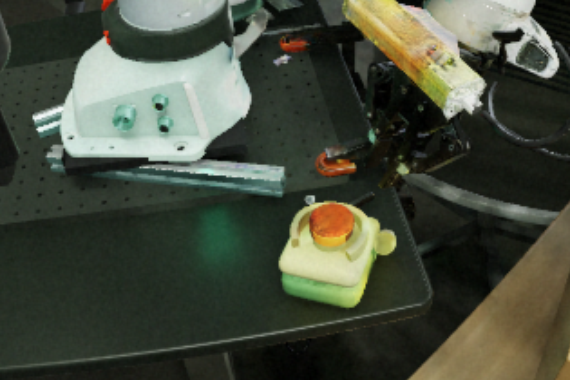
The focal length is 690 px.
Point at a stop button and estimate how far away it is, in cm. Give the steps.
Position in the image: (339, 277)
Edge pixels: (321, 302), (353, 206)
Size in the image = √((353 − 321)² + (302 − 206)²) = 101 px
Physical size ≈ 9.3 cm
Depth = focal length × physical size / size in the image = 690 × 9.3 / 101 = 63.5 cm
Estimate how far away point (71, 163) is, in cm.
74.1
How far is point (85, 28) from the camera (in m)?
1.04
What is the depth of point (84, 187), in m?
0.76
